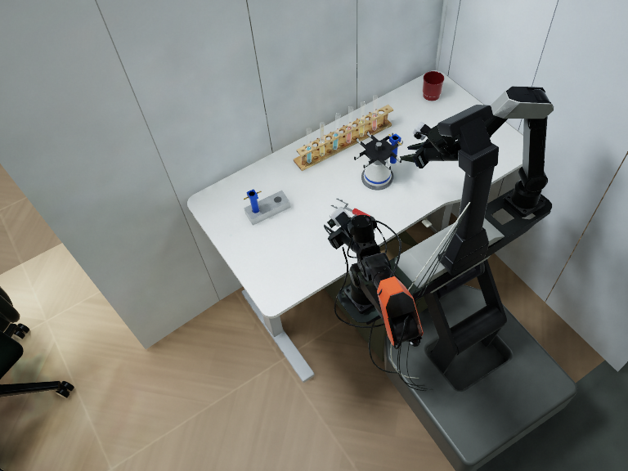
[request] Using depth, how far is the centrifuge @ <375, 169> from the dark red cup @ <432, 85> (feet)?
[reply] About 1.6 ft
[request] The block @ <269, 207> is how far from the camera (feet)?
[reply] About 6.6 ft
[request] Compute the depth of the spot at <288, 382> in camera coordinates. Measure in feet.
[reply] About 8.1 ft
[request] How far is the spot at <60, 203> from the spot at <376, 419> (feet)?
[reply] About 4.8 ft
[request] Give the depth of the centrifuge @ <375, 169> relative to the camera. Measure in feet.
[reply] About 6.6 ft
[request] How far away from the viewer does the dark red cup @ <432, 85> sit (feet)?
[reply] About 7.4 ft
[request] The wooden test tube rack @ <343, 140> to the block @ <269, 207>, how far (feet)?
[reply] About 1.4 ft
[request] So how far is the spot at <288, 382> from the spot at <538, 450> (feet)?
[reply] About 3.4 ft
